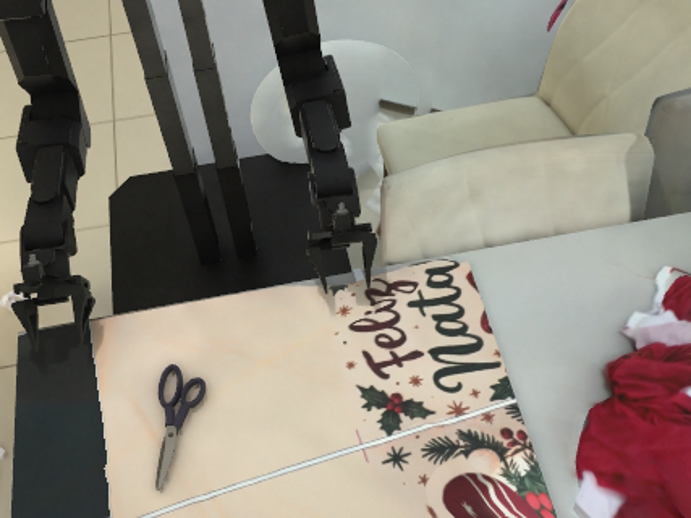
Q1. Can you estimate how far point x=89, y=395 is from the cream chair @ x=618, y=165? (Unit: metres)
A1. About 0.96 m.

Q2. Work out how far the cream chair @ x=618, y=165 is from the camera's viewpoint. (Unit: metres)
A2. About 1.37 m.

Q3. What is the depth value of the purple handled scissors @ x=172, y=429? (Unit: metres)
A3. About 1.21 m.

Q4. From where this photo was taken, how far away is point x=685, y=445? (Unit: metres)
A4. About 1.12 m.

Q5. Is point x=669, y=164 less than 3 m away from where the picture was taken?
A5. Yes.

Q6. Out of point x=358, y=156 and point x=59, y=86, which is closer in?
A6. Point x=59, y=86.

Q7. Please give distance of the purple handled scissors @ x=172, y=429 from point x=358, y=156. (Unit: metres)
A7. About 1.20 m.

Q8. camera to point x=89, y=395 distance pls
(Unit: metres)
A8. About 1.26 m.

